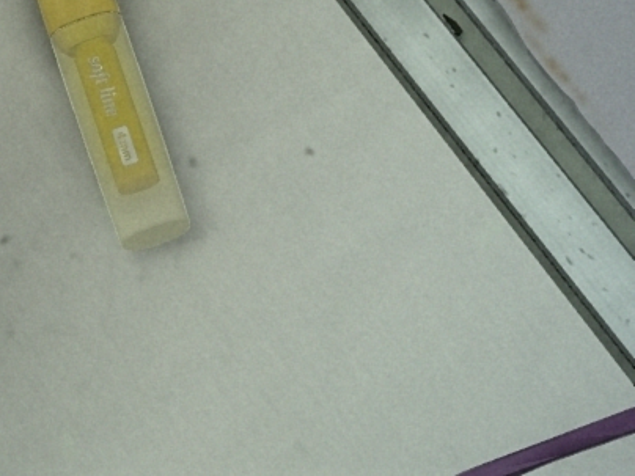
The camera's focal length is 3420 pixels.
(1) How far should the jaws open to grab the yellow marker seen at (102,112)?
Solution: 1.0 inches.
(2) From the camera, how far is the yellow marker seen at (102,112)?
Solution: 43.5 inches.
